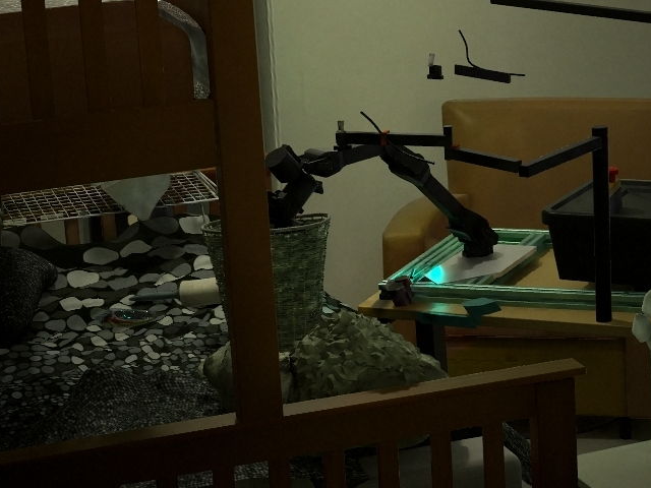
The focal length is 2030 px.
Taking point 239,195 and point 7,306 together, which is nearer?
point 239,195

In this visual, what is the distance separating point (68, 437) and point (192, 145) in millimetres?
779

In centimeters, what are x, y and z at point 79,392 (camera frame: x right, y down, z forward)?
(-47.5, 28.8, 392.8)

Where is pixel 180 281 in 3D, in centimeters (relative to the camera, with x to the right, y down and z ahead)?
(-34.8, 8.9, 488.6)

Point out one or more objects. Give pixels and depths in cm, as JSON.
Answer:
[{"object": "lint roller", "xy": [198, 298], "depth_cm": 473.5}]

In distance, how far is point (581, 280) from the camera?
4.501m

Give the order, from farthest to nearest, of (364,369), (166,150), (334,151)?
1. (334,151)
2. (364,369)
3. (166,150)

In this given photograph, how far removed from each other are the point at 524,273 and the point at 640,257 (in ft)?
1.331

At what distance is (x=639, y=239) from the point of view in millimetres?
4395

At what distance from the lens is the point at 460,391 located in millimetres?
3566

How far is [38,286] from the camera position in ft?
15.574

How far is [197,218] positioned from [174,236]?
12.7 cm

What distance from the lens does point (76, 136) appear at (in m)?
3.274

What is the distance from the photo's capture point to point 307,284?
4.324 metres

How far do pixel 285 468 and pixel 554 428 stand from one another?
50.0 cm

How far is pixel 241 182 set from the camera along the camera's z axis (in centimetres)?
336.2

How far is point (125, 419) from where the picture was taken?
12.554 feet

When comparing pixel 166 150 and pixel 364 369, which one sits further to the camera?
pixel 364 369
